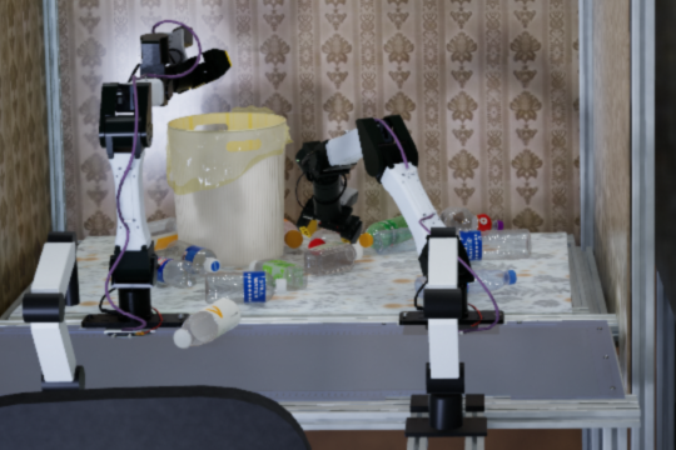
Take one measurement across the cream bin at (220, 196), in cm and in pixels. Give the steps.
True size ≈ 24.0 cm
Edges: (174, 189), (283, 184)
Apparent size = √((283 - 174)² + (189 - 184)²) = 109 px
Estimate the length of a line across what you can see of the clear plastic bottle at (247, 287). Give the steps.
True size ≈ 14.0 cm
Edges: (205, 287), (276, 287)
Apparent size = 276 - 205 = 71 px
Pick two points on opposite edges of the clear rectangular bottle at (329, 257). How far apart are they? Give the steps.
True size ≈ 6.4 cm
Edges: (327, 243), (333, 273)
Apparent size = √((333 - 327)² + (273 - 243)²) = 31 px
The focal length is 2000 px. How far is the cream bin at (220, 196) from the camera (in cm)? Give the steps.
Depth = focal length · true size / apparent size = 2000 · 24.0 / 109 = 440.4 cm
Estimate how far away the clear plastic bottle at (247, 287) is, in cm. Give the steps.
Depth = focal length · true size / apparent size = 2000 · 14.0 / 71 = 394.4 cm
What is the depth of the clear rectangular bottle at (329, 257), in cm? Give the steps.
Depth = focal length · true size / apparent size = 2000 · 6.4 / 31 = 412.9 cm
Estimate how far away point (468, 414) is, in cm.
326.3
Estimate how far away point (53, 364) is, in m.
3.136
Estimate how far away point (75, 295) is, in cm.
325.6
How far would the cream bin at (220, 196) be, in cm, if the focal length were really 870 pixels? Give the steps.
Depth = focal length · true size / apparent size = 870 · 24.0 / 109 = 191.6 cm
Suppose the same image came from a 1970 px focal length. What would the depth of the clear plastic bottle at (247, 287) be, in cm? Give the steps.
Depth = focal length · true size / apparent size = 1970 · 14.0 / 71 = 388.5 cm
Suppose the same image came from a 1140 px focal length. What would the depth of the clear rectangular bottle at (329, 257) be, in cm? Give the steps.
Depth = focal length · true size / apparent size = 1140 · 6.4 / 31 = 235.4 cm
